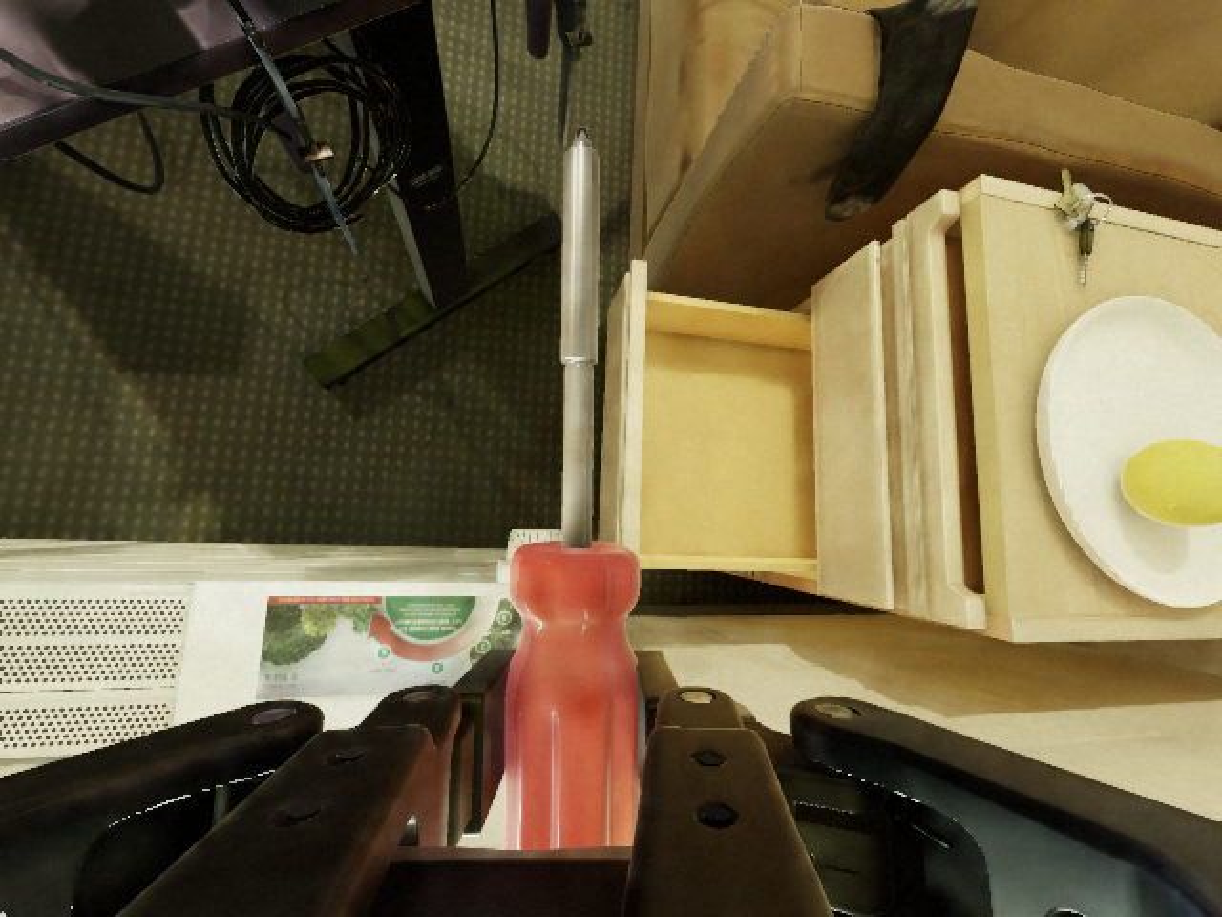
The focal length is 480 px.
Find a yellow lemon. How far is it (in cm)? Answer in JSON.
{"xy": [1152, 470], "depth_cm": 36.9}
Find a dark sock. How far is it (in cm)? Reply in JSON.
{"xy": [904, 127], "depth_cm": 45.0}
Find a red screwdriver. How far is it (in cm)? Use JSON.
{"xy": [550, 736], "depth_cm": 9.2}
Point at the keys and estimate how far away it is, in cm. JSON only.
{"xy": [1074, 195], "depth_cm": 43.2}
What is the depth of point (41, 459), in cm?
84.1
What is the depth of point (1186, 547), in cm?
41.3
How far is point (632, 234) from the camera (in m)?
1.000
